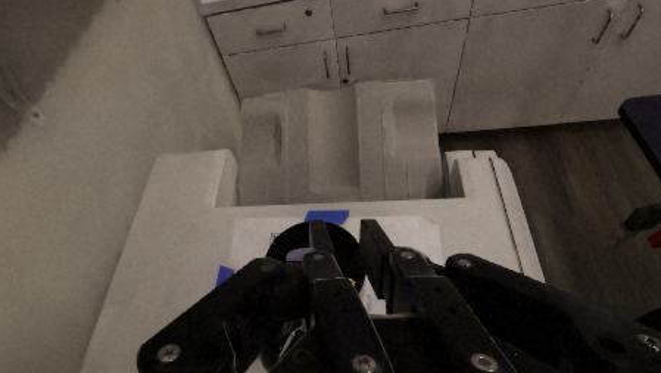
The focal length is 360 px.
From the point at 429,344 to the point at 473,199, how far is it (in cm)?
43.7

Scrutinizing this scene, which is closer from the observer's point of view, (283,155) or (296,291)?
(296,291)

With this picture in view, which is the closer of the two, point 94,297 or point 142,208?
point 142,208

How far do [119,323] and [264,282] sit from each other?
1.474ft

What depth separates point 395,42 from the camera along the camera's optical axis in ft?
4.439

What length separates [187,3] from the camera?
114.7 cm

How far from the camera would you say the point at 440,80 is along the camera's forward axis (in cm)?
150.1

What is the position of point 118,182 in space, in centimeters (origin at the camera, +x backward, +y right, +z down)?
(-75.7, -50.3, -1.1)

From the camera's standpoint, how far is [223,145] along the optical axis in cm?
137.9

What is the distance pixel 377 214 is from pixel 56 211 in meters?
0.576

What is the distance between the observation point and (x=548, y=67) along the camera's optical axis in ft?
4.797

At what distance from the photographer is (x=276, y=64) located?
1407 mm

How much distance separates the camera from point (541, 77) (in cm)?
150.0

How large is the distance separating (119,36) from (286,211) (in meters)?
0.657

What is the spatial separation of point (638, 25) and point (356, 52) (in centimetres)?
89.4

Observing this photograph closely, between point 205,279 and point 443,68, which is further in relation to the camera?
point 443,68

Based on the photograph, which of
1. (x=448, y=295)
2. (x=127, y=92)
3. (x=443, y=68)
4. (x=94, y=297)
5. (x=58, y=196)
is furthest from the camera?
(x=443, y=68)

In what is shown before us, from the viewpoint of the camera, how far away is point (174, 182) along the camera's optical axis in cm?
57.0

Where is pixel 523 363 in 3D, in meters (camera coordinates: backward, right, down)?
(-0.091, 0.043, 0.042)

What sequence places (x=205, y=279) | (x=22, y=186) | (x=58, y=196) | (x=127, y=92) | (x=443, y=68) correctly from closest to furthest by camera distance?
1. (x=205, y=279)
2. (x=22, y=186)
3. (x=58, y=196)
4. (x=127, y=92)
5. (x=443, y=68)

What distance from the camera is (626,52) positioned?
56.12 inches

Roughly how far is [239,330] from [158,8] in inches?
44.64

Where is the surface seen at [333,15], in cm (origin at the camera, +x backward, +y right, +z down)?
(-126.0, -1.6, -58.9)
